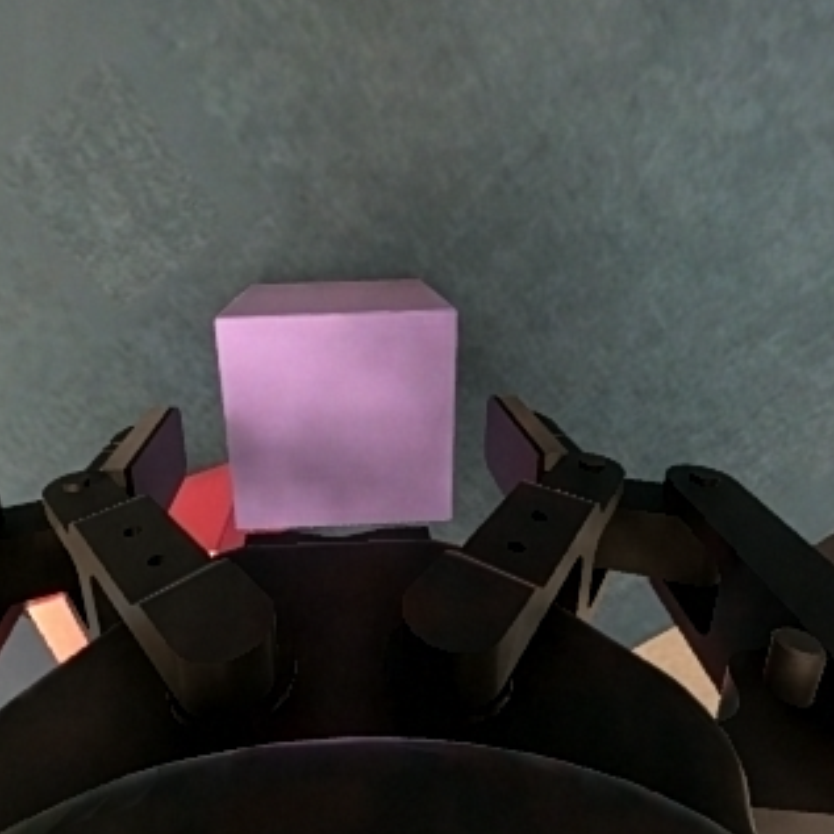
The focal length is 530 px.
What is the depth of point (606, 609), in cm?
26.7
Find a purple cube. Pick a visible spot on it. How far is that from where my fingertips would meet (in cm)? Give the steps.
Where the fingertips would meet: pixel (334, 425), depth ≈ 15.6 cm
Purple cube: pixel (382, 443), depth ≈ 16.3 cm
Forward = object depth - fingertip depth = 16.3 - 15.6 = 0.7 cm
Right of the fingertips ≈ 1.5 cm
Down from the fingertips ≈ 0.7 cm
Total distance = √(forward² + right² + down²) = √(0.7² + 1.5² + 0.7²) = 1.8 cm
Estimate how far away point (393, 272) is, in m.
0.217
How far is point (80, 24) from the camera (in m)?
0.190
